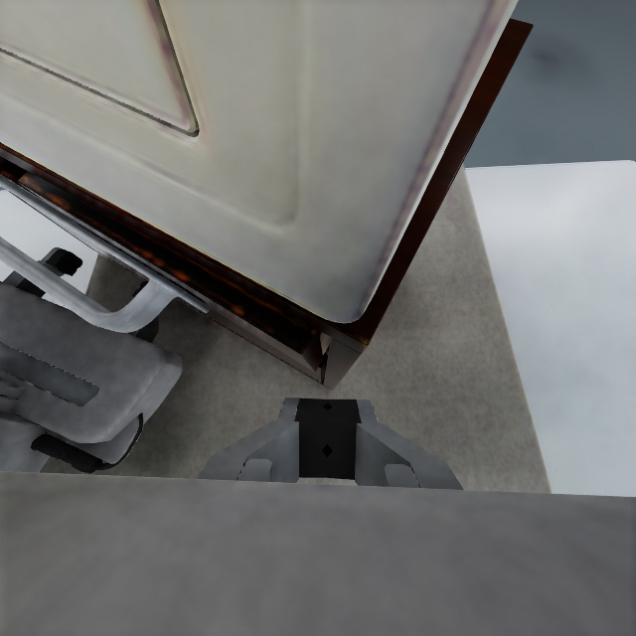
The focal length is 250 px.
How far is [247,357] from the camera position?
0.282 meters

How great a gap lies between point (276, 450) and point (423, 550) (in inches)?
1.66

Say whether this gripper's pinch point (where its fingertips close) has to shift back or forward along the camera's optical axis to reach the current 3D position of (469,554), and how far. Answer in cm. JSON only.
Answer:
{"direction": "back", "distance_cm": 6.3}

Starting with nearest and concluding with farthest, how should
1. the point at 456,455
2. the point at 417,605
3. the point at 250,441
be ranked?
the point at 417,605
the point at 250,441
the point at 456,455

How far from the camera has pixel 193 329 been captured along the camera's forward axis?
0.293 meters

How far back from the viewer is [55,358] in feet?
0.595

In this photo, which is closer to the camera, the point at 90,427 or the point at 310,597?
the point at 310,597

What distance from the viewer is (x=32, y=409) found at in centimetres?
16.8

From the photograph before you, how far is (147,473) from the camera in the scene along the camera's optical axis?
0.245 meters

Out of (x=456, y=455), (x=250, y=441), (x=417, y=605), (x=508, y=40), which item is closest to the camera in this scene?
(x=417, y=605)

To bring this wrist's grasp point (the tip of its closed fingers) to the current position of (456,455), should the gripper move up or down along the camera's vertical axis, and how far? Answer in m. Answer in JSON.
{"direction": "down", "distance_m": 0.099}

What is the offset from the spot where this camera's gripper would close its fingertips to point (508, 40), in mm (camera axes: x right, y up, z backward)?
(84, 163, -26)

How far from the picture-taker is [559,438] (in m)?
0.302

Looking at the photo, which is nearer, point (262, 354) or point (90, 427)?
point (90, 427)

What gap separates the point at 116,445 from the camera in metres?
0.174

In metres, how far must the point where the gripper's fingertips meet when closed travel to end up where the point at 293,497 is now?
0.056

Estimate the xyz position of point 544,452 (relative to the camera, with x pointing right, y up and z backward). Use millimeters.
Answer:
(265, -158, -298)

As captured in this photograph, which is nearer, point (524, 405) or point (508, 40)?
point (508, 40)

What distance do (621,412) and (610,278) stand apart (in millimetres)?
192

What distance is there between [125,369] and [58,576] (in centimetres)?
18.8

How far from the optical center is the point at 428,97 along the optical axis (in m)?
0.023

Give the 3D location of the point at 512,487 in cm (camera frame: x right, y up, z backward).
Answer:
(18.2, -15.9, -23.9)

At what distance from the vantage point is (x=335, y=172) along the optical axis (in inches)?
1.31

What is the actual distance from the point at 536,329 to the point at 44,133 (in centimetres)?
46.9

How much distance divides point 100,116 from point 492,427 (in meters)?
0.335

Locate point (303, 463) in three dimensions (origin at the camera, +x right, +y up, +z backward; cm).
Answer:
(-0.4, -4.2, -7.4)

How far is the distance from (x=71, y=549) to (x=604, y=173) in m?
0.716
